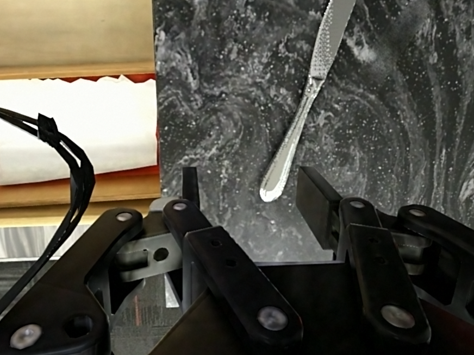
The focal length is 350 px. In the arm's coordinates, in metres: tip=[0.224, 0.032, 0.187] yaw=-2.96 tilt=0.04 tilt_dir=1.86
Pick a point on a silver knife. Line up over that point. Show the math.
Silver knife: at (275, 186)
Going straight down, the gripper lands at: (220, 113)
Error right in the image ≈ 0.050 m
Error up in the image ≈ -0.064 m
Image right, in the arm's axes = (cos(yaw), sin(yaw)) = (cos(-2.96), sin(-2.96)) = (-0.984, -0.181)
Image up, in the arm's axes = (-sin(yaw), cos(yaw)) = (0.181, -0.984)
Move = error right * image right + error up * image up = 0.050 * (-0.984, -0.181) + (-0.064) * (0.181, -0.984) = (-0.061, 0.054) m
Goal = tip + move = (0.224, 0.032) + (-0.061, 0.054) = (0.163, 0.086) m
Distance to move = sqrt((-0.061)^2 + 0.054^2) = 0.081 m
Lined up already (within 0.02 m)? 0.081 >= 0.02, so no
